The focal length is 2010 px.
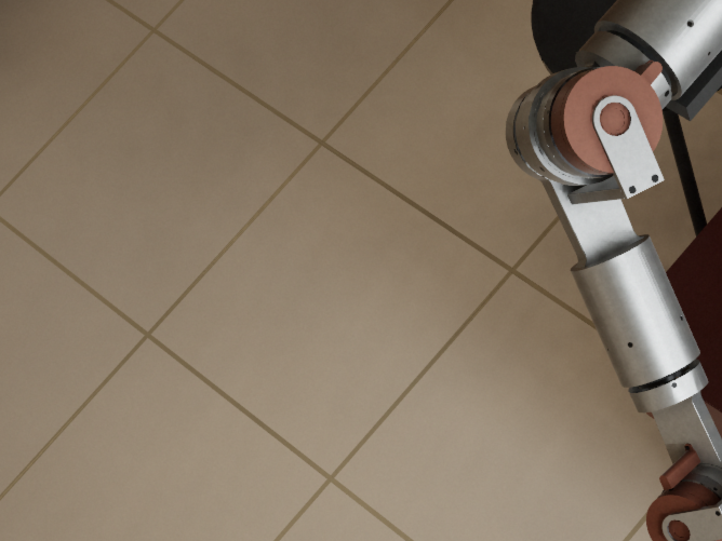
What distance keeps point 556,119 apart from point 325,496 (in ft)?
4.955

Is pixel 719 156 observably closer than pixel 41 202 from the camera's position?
Yes

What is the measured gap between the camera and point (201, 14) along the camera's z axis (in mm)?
3713

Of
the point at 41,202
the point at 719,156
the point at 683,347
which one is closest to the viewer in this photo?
the point at 683,347

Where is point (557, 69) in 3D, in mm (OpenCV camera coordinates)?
(276, -283, 2834)

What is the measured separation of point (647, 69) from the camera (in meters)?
1.765

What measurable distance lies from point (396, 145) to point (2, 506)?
35.47 inches

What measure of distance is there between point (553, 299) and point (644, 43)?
1.422 m

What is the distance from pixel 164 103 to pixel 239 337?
52.4cm

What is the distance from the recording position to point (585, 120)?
1.741 meters

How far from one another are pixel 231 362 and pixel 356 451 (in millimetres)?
290

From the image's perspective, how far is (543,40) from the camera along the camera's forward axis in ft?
9.382

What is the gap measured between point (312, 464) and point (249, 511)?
12.6cm

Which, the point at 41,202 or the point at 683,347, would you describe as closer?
the point at 683,347

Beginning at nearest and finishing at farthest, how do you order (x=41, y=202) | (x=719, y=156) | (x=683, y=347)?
1. (x=683, y=347)
2. (x=719, y=156)
3. (x=41, y=202)

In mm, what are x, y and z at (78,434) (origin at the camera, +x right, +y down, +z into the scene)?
(-473, 275, 3359)

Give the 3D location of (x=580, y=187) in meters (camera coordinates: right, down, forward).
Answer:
(0.206, -0.078, 1.880)

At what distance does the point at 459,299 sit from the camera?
3262 millimetres

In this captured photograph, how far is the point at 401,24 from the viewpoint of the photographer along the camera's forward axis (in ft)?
11.694

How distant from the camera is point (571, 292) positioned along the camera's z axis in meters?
3.207

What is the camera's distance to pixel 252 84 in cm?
360.0

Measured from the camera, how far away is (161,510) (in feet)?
10.638
